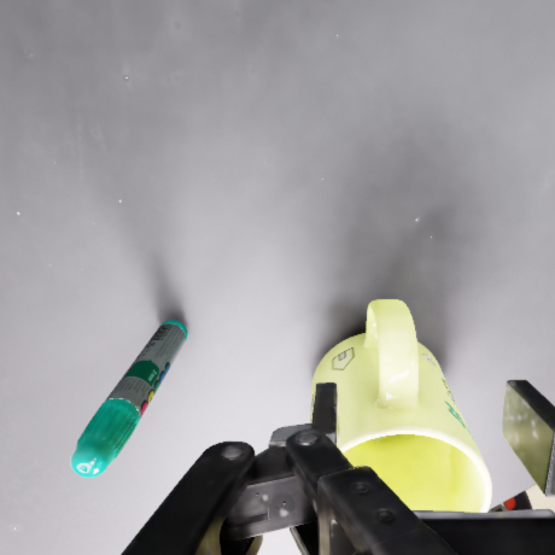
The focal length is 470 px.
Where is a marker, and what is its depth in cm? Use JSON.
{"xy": [156, 362], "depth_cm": 23.5}
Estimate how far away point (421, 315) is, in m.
0.278
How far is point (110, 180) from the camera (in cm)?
24.4
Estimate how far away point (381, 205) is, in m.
0.249
